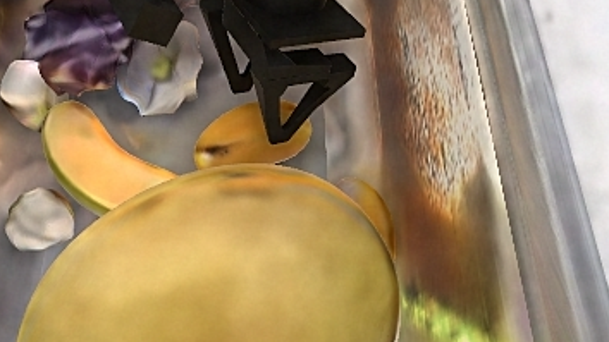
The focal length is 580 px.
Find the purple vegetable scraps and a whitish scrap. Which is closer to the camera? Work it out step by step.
Purple vegetable scraps: at (78, 38), depth ~ 45.1 cm
Whitish scrap: at (43, 227), depth ~ 39.0 cm
Comparison: 39.0 < 45.1
Closer to the camera: whitish scrap
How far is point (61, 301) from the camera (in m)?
0.273
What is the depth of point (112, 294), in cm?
26.5
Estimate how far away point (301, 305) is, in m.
0.271
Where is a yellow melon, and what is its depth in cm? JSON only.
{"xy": [215, 270], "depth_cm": 26.8}
